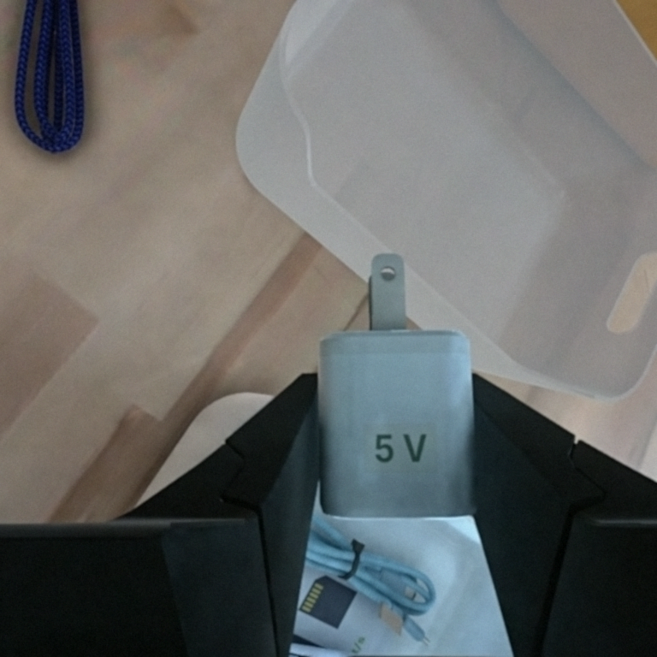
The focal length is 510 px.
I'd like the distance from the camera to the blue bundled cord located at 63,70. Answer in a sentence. That's 18.8 cm.
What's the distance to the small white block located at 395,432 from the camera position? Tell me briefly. Looks like 8.5 cm.
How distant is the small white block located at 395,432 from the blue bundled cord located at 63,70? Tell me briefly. Around 18.6 cm, point to point.
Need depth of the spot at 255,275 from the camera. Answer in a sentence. It's roughly 23.0 cm from the lens.
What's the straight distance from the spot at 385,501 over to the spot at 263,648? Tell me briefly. 2.8 cm
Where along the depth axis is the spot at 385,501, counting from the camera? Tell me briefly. Around 8.4 cm.
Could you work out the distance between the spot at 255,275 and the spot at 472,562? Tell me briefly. Somewhere around 19.1 cm.
